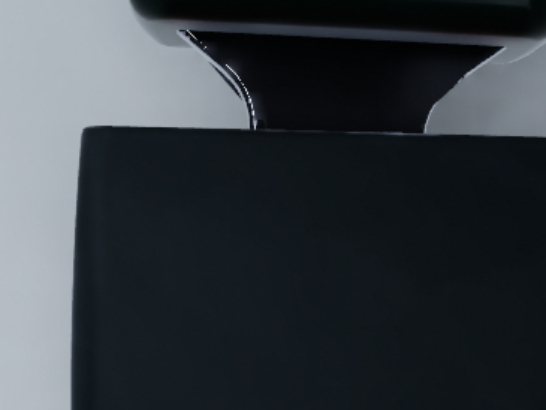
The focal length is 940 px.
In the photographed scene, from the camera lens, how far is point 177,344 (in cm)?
8.3

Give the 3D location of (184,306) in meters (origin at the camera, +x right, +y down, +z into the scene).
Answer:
(-0.008, 0.009, 0.083)

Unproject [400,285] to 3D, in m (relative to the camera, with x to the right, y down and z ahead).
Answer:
(0.011, 0.007, 0.083)

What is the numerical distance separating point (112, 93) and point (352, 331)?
104 mm

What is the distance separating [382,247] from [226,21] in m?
0.03

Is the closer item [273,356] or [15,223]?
[273,356]

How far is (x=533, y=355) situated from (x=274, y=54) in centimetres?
4.2

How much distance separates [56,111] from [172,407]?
0.336 ft

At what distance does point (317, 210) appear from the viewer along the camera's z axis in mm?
83

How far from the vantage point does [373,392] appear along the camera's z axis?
8.3 centimetres

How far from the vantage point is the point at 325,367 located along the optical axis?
8.3 cm

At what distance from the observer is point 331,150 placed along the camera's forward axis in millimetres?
83

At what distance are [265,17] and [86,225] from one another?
2.8 cm

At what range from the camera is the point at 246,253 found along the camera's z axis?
8.3cm

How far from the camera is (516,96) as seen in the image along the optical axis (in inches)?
6.87

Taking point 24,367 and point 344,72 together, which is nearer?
point 344,72

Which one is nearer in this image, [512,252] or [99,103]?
[512,252]

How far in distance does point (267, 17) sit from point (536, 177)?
0.03m

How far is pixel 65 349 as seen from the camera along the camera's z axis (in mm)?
171

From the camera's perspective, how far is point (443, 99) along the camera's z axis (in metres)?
0.17

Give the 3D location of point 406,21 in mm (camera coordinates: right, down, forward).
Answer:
(13, -18, 94)
